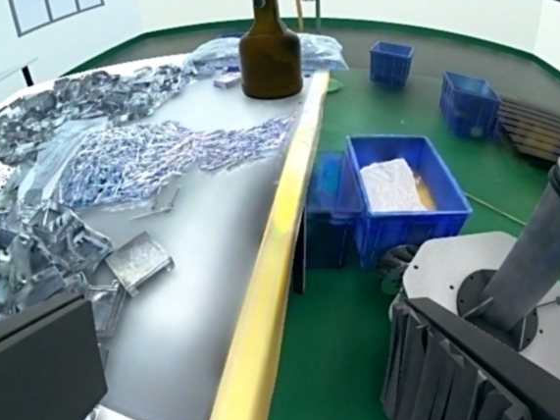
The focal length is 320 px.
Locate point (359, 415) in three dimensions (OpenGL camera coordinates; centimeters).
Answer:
(23.1, -58.1, -75.1)

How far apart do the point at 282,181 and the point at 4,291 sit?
264 mm

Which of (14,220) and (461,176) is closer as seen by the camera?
(14,220)

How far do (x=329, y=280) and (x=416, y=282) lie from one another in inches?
17.03

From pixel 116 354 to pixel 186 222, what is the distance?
12.9 centimetres

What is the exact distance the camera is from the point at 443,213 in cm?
90.7

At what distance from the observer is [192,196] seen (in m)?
0.29

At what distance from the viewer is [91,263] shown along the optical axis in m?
0.22

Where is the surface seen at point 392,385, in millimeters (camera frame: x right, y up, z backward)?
(26, -39, -61)

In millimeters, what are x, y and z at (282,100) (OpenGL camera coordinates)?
(5, 165, -458)

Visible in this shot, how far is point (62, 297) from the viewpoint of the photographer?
6.2 cm

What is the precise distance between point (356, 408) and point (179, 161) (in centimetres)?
82.6

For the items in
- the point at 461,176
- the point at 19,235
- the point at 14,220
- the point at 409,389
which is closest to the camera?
the point at 409,389

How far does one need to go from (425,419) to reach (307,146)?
0.33 meters

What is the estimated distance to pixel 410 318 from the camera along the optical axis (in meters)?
0.06

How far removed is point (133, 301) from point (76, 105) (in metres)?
0.46

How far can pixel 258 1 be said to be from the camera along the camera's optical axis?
352 millimetres

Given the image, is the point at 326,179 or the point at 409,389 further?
the point at 326,179

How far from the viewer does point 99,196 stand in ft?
0.97

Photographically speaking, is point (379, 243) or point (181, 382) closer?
point (181, 382)

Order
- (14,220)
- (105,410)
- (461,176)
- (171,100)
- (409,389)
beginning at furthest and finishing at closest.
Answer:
(461,176) → (171,100) → (14,220) → (105,410) → (409,389)

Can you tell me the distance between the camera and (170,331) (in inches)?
7.51

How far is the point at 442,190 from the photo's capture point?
1.11 meters
